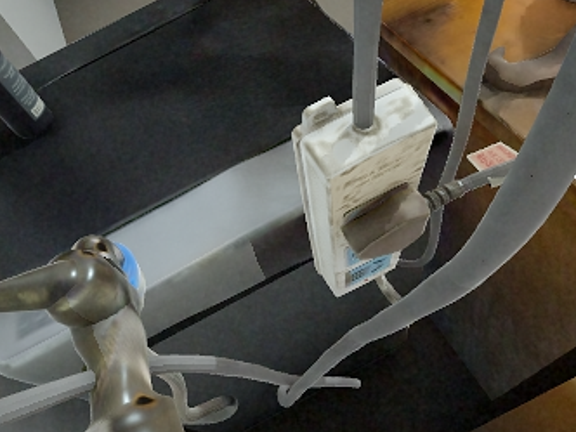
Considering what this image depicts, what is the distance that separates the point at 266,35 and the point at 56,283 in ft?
1.84

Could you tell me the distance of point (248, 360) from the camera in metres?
0.73

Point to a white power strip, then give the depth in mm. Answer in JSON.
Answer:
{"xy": [325, 153], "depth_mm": 173}

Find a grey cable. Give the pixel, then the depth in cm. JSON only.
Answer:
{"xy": [484, 33], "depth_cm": 17.9}

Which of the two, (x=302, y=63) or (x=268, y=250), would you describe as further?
(x=302, y=63)

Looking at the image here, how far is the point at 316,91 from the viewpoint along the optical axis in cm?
54.6

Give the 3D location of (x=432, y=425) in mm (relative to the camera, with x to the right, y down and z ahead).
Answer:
(342, 506, 1136)

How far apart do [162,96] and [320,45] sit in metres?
0.23

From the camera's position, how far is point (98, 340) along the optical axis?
15.8cm

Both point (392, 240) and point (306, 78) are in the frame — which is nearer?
point (392, 240)

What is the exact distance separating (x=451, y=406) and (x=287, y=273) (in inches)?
32.41

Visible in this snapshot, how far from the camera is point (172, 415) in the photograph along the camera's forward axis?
160 mm

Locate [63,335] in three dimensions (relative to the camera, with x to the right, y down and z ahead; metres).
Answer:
(-0.230, 0.122, 0.430)

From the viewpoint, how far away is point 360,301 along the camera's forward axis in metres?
0.76

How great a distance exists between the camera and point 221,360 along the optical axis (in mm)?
215

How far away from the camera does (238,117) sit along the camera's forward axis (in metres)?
0.55

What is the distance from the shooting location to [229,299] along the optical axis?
541 mm

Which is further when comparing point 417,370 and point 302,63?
point 417,370

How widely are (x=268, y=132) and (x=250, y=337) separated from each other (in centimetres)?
31.0
